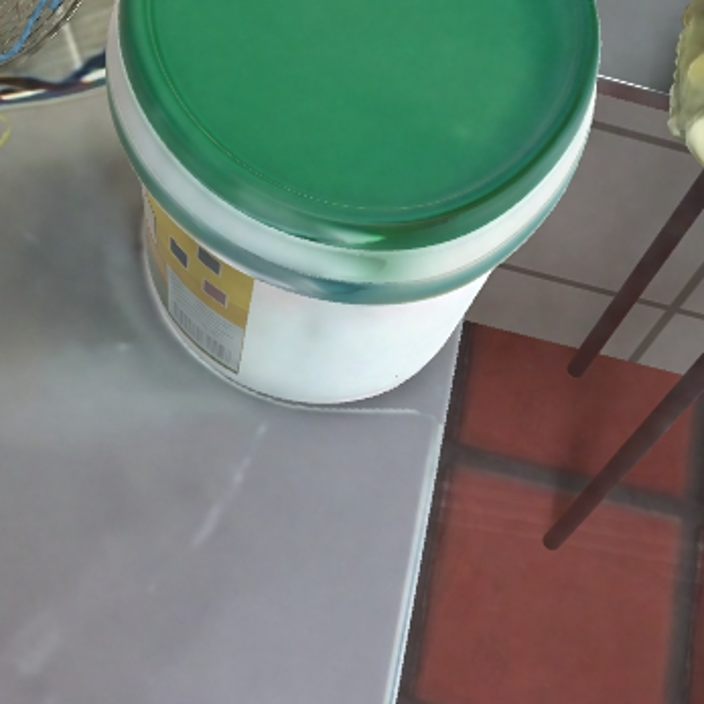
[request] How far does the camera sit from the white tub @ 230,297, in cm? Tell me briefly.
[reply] 50.1 centimetres, roughly.
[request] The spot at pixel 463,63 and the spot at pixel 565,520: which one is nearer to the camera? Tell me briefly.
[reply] Pretty sure it's the spot at pixel 463,63.
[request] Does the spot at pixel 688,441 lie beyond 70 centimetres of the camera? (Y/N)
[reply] Y
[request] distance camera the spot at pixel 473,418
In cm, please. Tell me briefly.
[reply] Estimated at 155.2 centimetres.
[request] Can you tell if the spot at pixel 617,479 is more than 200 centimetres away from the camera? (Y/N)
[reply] N
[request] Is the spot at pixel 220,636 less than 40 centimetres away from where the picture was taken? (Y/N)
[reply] N
